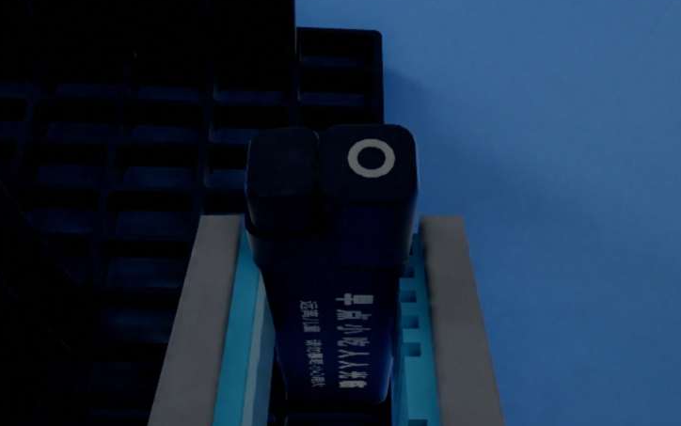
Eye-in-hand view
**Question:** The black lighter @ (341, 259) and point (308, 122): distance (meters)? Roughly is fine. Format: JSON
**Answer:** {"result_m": 0.10}

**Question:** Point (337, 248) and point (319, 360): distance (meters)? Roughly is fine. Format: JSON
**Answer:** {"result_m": 0.04}

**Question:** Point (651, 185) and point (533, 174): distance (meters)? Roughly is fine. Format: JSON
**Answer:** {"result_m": 0.03}

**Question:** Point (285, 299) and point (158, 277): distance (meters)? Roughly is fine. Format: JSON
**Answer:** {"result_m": 0.08}

